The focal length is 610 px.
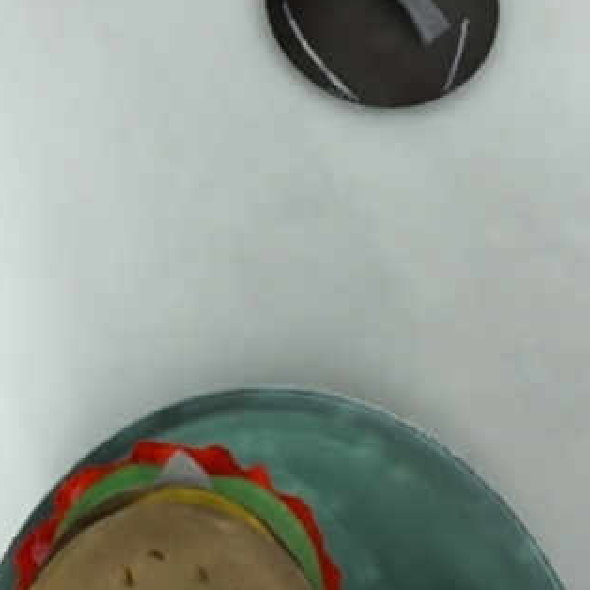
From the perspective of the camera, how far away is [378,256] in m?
0.29

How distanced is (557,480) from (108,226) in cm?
21.4

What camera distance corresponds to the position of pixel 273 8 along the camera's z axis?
275mm

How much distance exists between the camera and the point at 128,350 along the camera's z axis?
0.26 meters

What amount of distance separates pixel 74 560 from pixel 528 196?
253 millimetres

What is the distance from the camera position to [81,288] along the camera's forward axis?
26.0cm

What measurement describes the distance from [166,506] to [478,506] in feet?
0.34

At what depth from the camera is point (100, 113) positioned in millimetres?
263

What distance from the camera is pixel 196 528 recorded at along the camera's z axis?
0.414 feet

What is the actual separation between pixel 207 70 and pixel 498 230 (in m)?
0.15

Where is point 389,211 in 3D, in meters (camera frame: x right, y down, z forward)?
(0.040, -0.041, 0.290)

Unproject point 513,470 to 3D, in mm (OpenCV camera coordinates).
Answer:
(84, 66, 296)

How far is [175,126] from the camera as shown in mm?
270

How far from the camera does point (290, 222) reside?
280 millimetres
